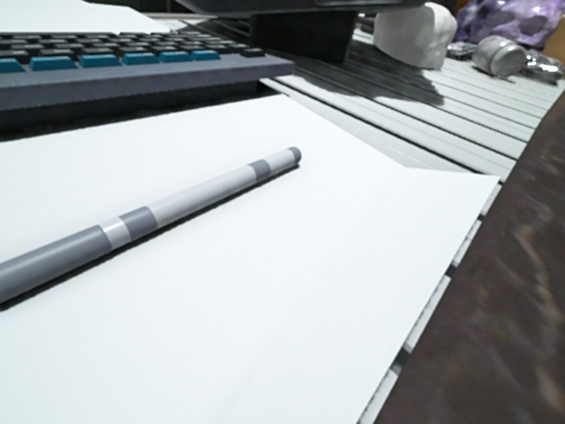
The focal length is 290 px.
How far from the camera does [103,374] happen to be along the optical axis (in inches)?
2.41

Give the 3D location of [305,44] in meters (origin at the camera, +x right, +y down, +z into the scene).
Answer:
(0.024, -0.170, 0.298)

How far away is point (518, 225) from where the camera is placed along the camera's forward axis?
130mm

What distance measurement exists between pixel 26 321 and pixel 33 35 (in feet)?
0.608

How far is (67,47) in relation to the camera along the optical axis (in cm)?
15.3

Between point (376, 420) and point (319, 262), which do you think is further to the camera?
point (319, 262)

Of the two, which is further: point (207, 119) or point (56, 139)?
point (207, 119)

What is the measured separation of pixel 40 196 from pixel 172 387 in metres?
0.079

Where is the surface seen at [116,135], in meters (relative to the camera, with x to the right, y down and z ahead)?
(-0.075, -0.034, 0.132)

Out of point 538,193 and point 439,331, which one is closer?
point 439,331

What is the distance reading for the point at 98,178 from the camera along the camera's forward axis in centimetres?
10.8

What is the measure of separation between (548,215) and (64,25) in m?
0.376

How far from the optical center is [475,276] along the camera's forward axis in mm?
102

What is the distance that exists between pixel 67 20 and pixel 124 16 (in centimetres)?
6.6

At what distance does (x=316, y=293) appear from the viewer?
8.3cm

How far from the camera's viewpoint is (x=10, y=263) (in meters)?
0.068

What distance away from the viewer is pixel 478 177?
0.414 ft
